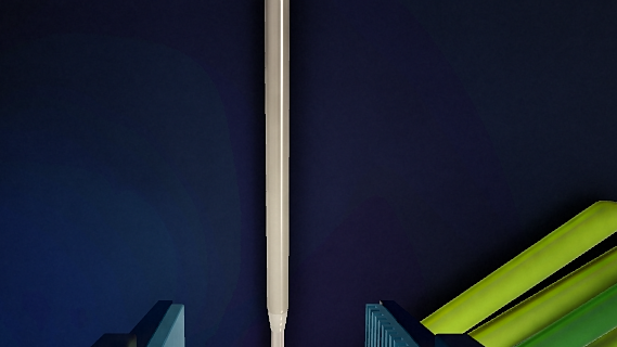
Determine whether the yellow swatter seen at (487, 288) is within 0.2 m of the end-effector fingertips. Reply YES or NO.
Answer: YES
vertical distance from gripper axis to the white rod (end-effector frame)?
Answer: 0.057 m up
If I'm the end effector, what's the offset to the point at (350, 177) from my fingertips?
Answer: 0.029 m to the right; 0.038 m up; 0.070 m forward
